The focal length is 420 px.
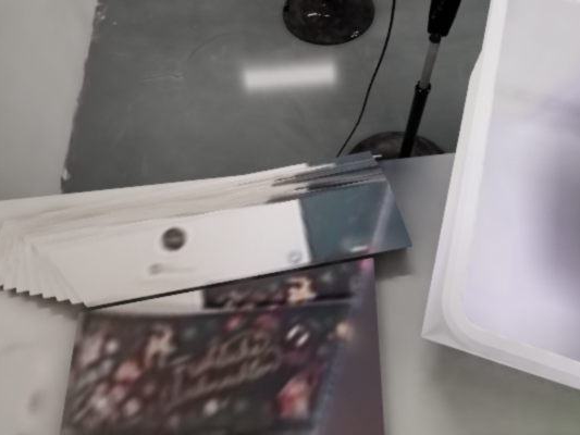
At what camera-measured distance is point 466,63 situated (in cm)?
164.3

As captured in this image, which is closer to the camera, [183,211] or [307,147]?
[183,211]

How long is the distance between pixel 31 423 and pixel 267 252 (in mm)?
225

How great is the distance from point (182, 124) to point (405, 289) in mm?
1430

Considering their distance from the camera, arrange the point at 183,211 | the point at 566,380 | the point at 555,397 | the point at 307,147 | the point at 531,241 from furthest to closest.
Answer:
the point at 307,147, the point at 183,211, the point at 531,241, the point at 555,397, the point at 566,380

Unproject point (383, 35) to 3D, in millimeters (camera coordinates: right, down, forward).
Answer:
(389, -758, 1746)

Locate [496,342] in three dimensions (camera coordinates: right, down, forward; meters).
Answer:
(0.105, 0.063, 0.211)

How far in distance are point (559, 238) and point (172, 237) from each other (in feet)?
1.07

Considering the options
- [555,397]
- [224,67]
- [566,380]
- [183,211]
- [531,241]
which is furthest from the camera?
[224,67]

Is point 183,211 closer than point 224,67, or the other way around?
point 183,211

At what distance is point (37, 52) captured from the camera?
1478 millimetres

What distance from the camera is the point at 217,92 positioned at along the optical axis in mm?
1682

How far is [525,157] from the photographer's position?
37.8 centimetres

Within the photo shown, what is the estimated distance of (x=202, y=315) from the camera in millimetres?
340

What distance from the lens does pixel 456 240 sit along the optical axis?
0.771 feet

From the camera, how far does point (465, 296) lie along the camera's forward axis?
319 mm

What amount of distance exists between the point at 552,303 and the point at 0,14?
161.3cm

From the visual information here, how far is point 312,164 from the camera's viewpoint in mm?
416

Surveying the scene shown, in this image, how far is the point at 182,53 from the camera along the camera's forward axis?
179.3 cm

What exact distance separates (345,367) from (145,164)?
55.20 inches

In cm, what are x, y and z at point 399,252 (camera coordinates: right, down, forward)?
(9.7, 3.1, 37.1)

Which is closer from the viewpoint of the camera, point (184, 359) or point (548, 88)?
point (184, 359)

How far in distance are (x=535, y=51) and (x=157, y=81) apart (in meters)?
1.61
